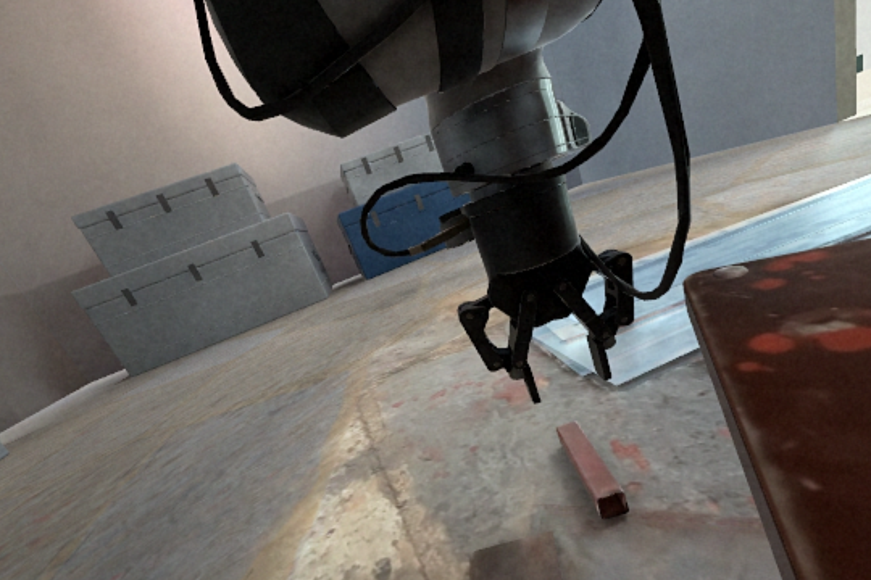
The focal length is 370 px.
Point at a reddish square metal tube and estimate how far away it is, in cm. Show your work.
Pixel: (592, 469)
Edge pixels: (567, 424), (618, 515)
Span in pixels = sqrt((618 - 567)^2 + (515 - 424)^2) = 104 px
Actual span: about 10.5 cm
Distance = focal length * actual span / span in pixels = 370 * 10.5 / 104 = 37.4 cm
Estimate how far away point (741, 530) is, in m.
0.274
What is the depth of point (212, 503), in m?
0.576
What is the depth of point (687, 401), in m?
0.414
